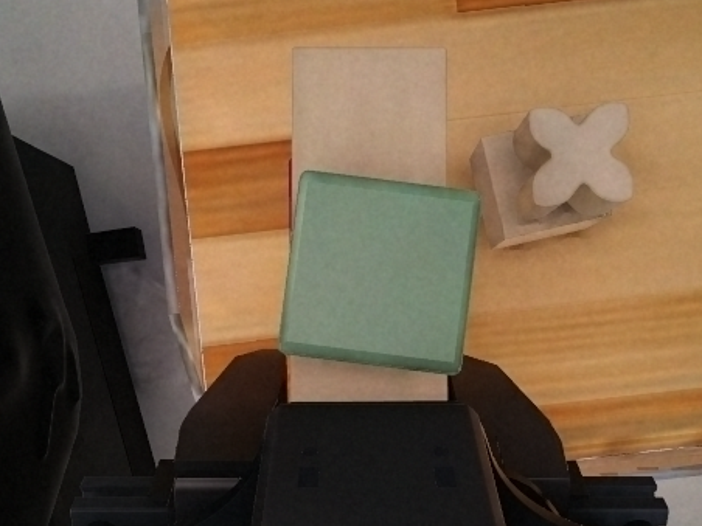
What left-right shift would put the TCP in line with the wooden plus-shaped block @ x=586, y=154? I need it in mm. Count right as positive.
54

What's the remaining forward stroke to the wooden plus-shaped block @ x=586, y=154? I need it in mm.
43

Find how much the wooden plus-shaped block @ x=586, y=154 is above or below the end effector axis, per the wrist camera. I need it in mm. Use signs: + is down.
-42

